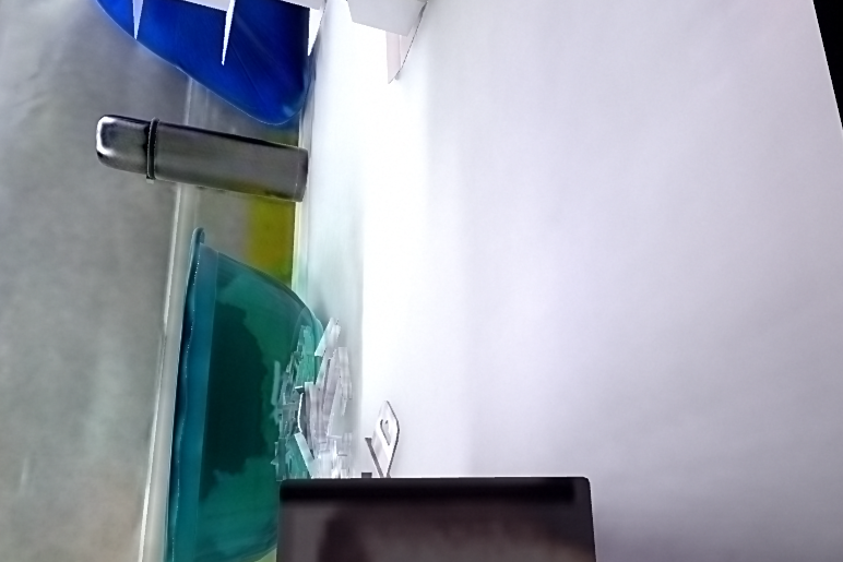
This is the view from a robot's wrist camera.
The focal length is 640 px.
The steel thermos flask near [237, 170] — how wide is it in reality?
The physical width of the steel thermos flask near [237, 170] comes out to 6.6 centimeters.
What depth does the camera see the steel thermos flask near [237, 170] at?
Relative to the camera, the steel thermos flask near [237, 170] sits at a depth of 76.7 centimeters.
